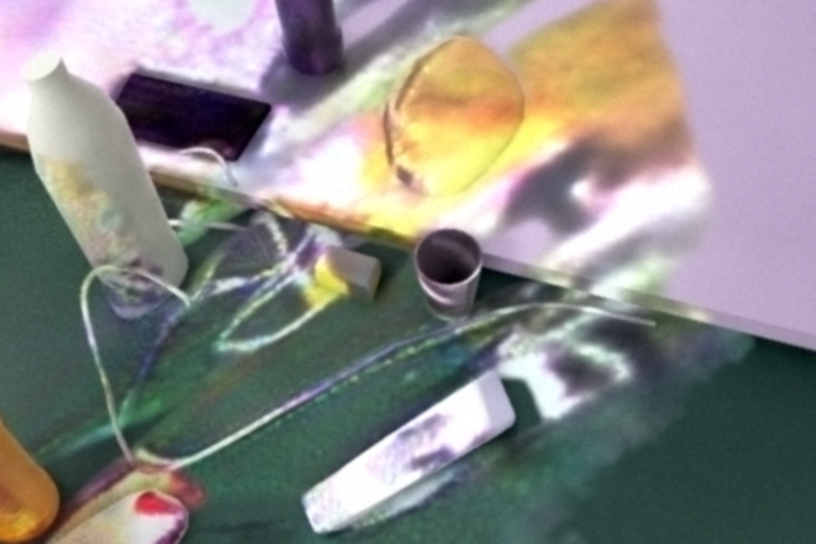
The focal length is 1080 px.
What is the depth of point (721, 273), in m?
0.953
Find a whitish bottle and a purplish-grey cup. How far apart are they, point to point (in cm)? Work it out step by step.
Whitish bottle: at (78, 168), depth ≈ 79.7 cm
Purplish-grey cup: at (451, 262), depth ≈ 97.7 cm
Gap in the image plane ≈ 28.4 cm
Depth gap = 97.7 − 79.7 = 18.0 cm
Distance = √(gap in the image plane² + depth gap²) = √(28.4² + 18.0²) = 33.6 cm
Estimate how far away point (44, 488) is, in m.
0.869
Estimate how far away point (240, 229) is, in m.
1.025
